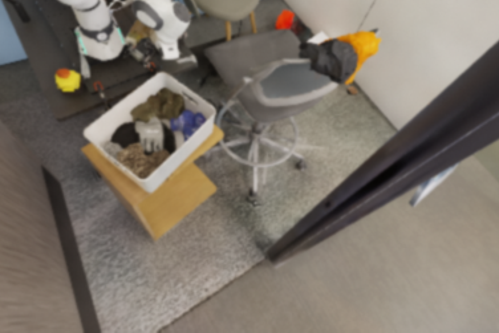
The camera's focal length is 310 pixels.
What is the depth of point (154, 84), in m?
1.251
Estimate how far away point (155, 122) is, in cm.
125.7
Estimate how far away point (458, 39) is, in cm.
179.7
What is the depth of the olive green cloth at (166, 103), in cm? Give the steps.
Real size: about 19.4 cm
Edge pixels: (134, 107), (184, 102)
Size in the image = sqrt((184 - 134)^2 + (107 - 102)^2) = 50 px
Distance from the camera = focal length * real size / size in the image = 310 * 19.4 / 50 = 120.3 cm
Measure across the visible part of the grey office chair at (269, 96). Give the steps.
Real size: about 74.7 cm
Edge pixels: (267, 167), (272, 30)
Size in the image = sqrt((272 - 267)^2 + (167 - 30)^2) = 137 px
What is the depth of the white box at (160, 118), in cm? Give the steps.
Real size: about 39.8 cm
Edge pixels: (114, 165), (189, 90)
Size in the image = sqrt((189 - 114)^2 + (165 - 90)^2) = 106 px
Distance from the camera = focal length * real size / size in the image = 310 * 39.8 / 106 = 116.4 cm
